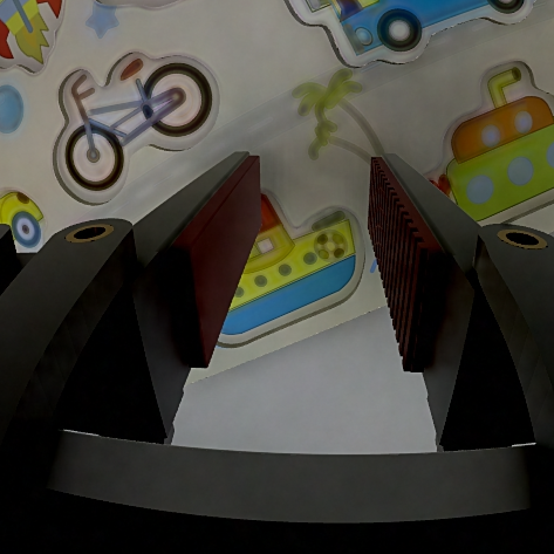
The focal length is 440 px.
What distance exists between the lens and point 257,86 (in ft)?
0.433

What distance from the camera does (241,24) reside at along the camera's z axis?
12.3 centimetres

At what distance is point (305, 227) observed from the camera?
15.5 centimetres

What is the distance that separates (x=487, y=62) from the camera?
4.69 inches

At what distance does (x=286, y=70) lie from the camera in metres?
0.129

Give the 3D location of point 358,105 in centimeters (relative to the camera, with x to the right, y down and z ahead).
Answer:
(2.5, -5.5, 13.1)

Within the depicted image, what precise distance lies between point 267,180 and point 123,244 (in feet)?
0.341

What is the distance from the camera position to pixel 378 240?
0.101m

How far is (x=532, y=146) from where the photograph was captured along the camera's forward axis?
0.132 m

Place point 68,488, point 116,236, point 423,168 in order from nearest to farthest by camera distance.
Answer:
1. point 68,488
2. point 116,236
3. point 423,168

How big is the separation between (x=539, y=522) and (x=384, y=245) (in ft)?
0.252

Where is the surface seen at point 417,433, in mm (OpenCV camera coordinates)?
(68, 77, 199)

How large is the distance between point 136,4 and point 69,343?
0.135 metres

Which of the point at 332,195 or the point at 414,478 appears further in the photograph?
the point at 332,195

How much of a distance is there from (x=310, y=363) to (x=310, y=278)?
43 millimetres

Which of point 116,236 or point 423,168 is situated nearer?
point 116,236

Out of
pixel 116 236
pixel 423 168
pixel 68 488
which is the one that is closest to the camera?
pixel 68 488

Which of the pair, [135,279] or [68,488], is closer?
[68,488]

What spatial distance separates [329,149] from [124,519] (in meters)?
0.132

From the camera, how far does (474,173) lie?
0.139m

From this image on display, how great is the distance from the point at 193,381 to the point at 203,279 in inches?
5.21

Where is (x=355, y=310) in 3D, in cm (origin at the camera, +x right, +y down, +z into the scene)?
(3.0, 1.3, 16.4)

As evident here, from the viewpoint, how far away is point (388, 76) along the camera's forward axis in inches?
4.96
